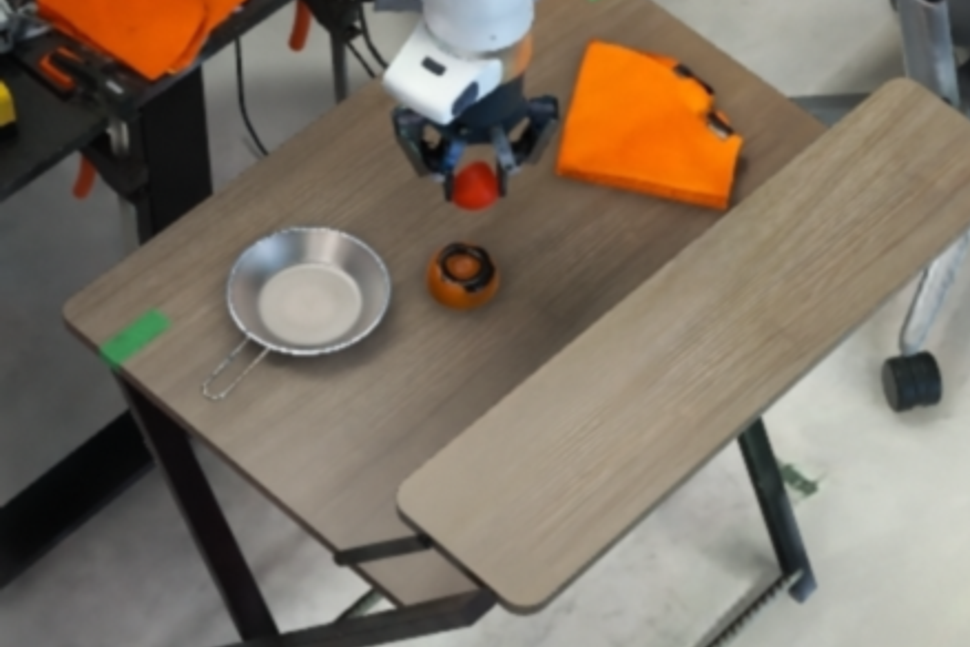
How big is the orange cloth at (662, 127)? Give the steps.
Actual span ≈ 15.9 cm
Opposite edges: (571, 106), (739, 146)
Span in the image = √((739 - 571)² + (146 - 106)²) = 173 px
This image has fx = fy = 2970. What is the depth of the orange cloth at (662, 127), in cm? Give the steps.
Depth = focal length · actual span / span in the image = 2970 · 15.9 / 173 = 273.0 cm
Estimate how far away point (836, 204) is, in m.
2.517
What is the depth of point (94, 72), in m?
2.622
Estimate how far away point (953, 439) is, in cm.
337.0
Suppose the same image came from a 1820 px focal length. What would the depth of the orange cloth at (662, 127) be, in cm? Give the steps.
Depth = focal length · actual span / span in the image = 1820 · 15.9 / 173 = 167.3 cm
